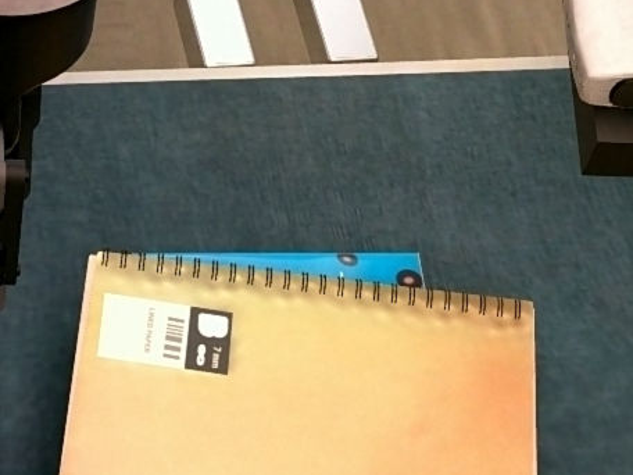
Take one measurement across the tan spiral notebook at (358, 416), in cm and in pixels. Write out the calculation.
Physical size: about 21.3 cm
Edges: (70, 388), (535, 434)
Size in pixels = sqrt((535 - 70)^2 + (434 - 388)^2) = 467 px
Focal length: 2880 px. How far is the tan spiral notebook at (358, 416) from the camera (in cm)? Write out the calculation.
Depth = focal length * physical size / size in pixels = 2880 * 21.3 / 467 = 131.4 cm
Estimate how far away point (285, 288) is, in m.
1.356
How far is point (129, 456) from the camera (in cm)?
127.6
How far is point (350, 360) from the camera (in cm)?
133.7
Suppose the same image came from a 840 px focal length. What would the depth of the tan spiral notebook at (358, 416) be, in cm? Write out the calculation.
Depth = focal length * physical size / size in pixels = 840 * 21.3 / 467 = 38.3 cm
